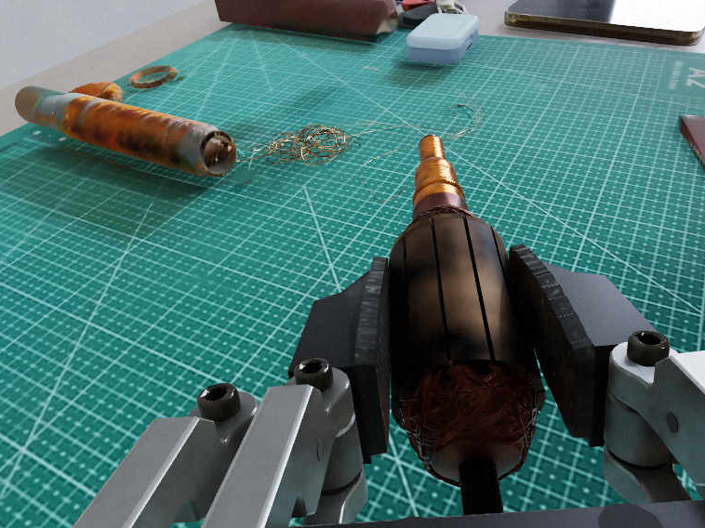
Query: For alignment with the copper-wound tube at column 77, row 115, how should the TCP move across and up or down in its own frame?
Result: 21.4 centimeters left, then 2.2 centimeters up
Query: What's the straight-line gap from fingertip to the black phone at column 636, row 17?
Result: 37.9 centimeters
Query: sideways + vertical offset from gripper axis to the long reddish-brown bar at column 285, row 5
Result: 11.9 centimeters left, then 10.0 centimeters up
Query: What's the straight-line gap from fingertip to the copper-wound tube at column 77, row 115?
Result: 29.3 centimeters
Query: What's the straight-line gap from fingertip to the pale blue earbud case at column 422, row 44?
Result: 29.9 centimeters
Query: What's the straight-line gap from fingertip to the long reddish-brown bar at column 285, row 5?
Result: 42.3 centimeters
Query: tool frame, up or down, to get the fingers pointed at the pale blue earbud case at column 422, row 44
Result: up
